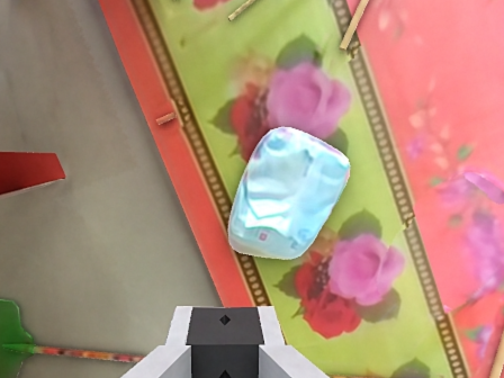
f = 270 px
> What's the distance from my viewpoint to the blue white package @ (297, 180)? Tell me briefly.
30.7 centimetres or so.
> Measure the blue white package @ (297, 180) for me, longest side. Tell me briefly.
around 15.7 centimetres
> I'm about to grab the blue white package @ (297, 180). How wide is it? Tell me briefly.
About 11.2 centimetres, judging by the image.
